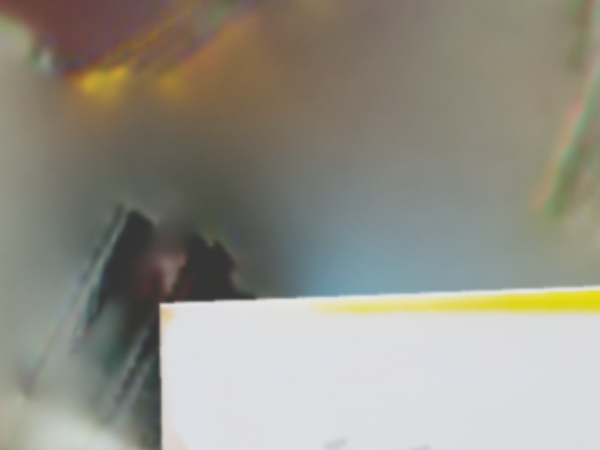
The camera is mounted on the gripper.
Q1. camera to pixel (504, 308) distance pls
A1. 10.4 centimetres.

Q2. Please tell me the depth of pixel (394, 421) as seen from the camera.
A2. 10.5 centimetres.

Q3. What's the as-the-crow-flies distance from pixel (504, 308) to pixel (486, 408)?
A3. 1.0 centimetres.

